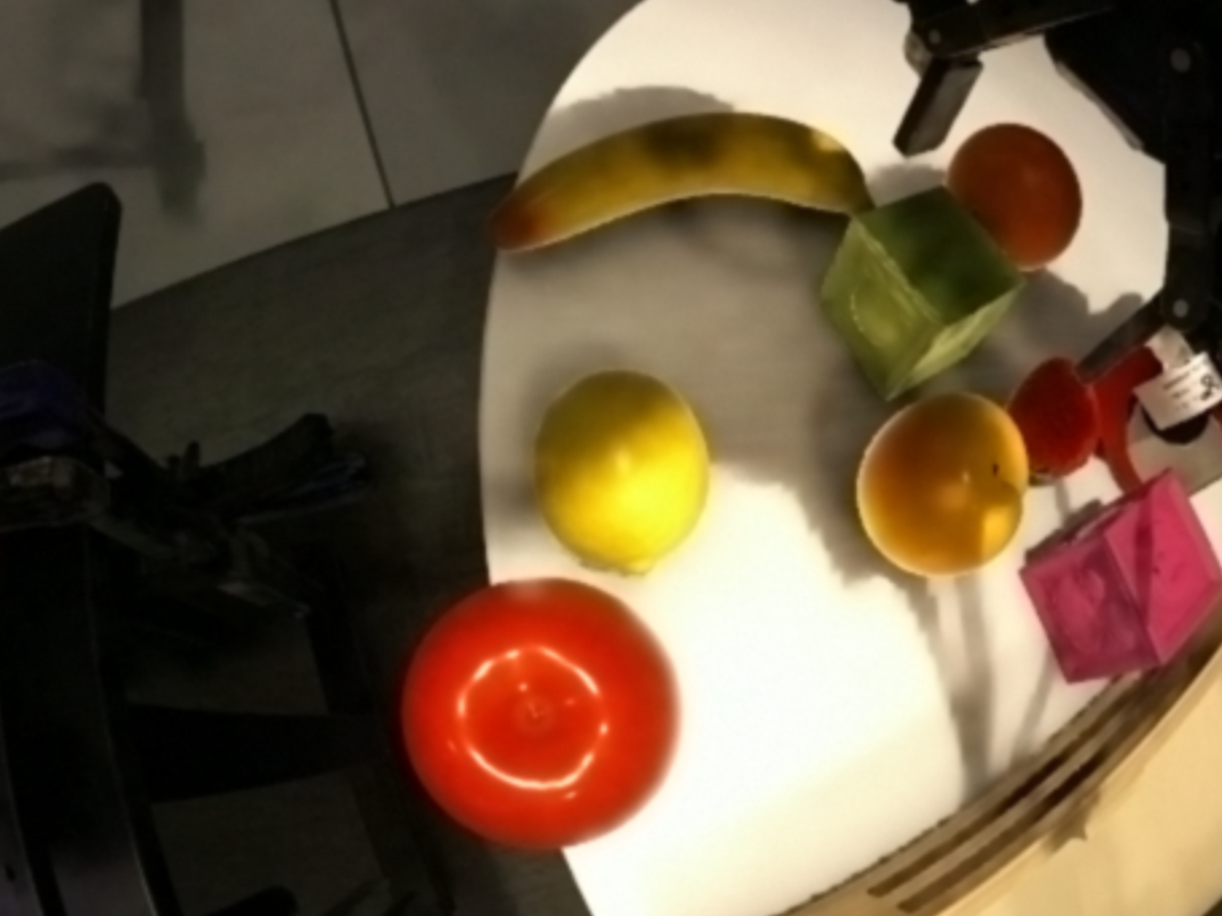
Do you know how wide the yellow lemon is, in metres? My estimate is 0.051 m.
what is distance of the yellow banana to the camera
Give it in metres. It's roughly 0.253 m from the lens.
